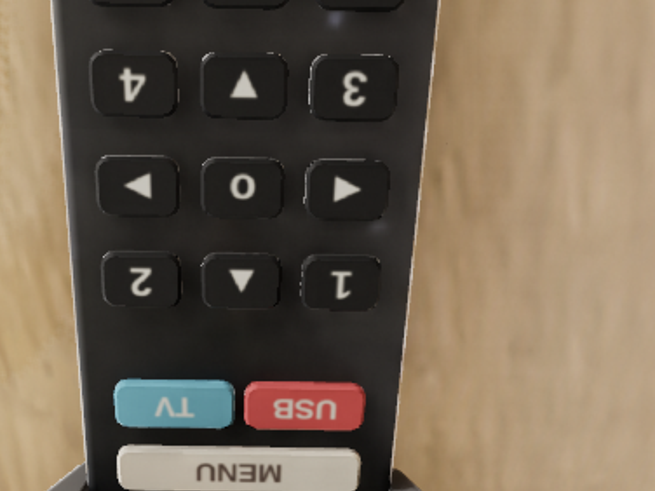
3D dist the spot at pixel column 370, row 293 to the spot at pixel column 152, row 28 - 3.7 centimetres.
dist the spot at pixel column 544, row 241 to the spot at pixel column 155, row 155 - 6.4 centimetres.
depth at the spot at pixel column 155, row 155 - 8.1 centimetres.
